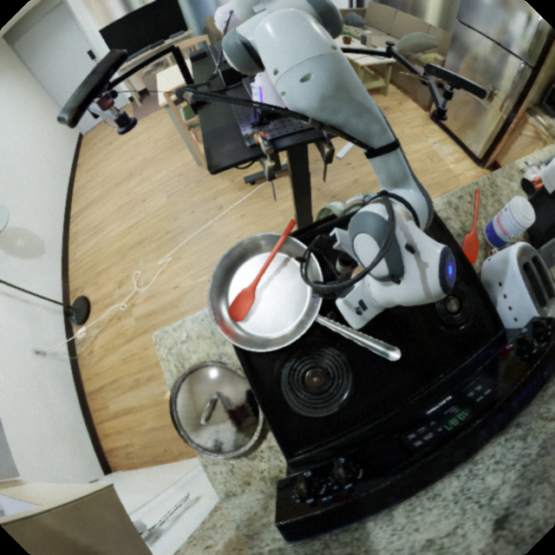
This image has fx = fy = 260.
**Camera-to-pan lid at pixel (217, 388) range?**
approximately 682mm

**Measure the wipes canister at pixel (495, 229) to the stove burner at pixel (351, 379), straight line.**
approximately 706mm

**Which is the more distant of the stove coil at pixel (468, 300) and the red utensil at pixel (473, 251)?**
the red utensil

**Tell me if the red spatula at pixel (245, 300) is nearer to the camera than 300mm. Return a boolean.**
false

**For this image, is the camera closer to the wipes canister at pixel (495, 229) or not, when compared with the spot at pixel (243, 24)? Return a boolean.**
false

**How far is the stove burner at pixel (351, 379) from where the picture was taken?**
approximately 603mm

